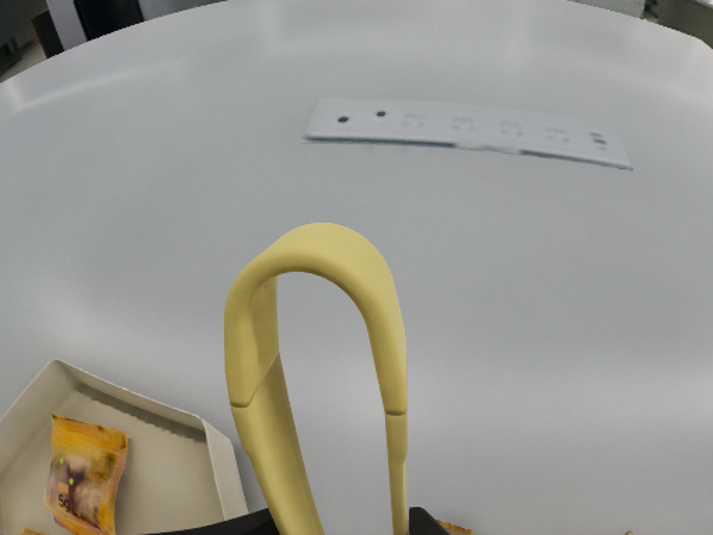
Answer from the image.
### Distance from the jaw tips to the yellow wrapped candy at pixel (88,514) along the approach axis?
4.0 cm.

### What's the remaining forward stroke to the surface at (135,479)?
7.3 cm.

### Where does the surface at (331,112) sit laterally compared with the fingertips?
Left: 6.0 cm.

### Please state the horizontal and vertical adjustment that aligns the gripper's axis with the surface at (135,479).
Left: 13.0 cm and down: 5.1 cm.

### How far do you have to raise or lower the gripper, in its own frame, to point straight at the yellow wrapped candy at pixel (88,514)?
Down: 5.9 cm.

